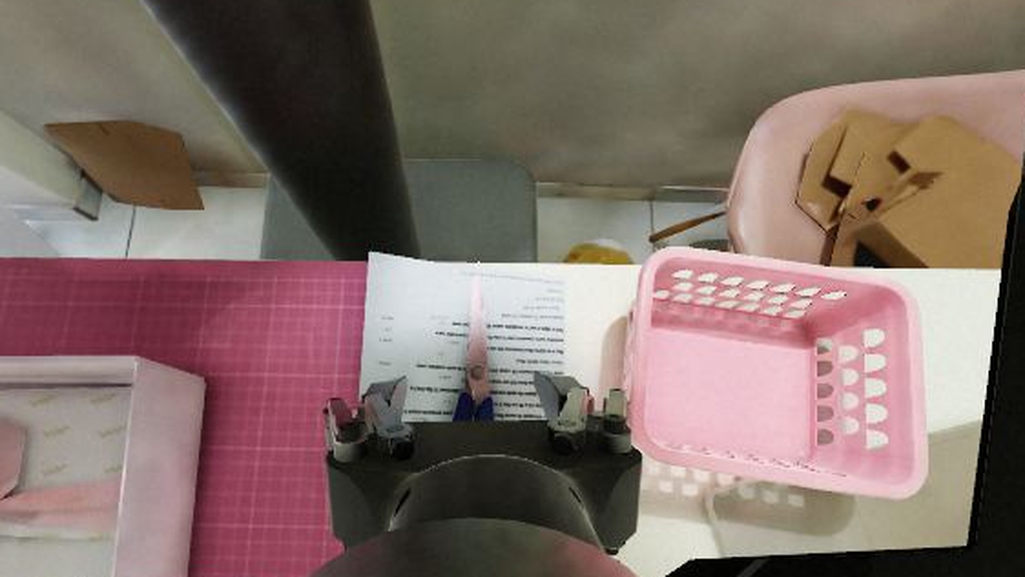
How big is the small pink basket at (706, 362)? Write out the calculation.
Physical size: about 16.4 cm
Edges: (625, 351), (924, 392)
Size in the image = sqrt((924 - 625)^2 + (392 - 351)^2) = 302 px
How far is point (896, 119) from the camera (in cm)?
62.3
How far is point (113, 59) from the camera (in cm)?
76.6
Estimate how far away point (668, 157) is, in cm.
96.9
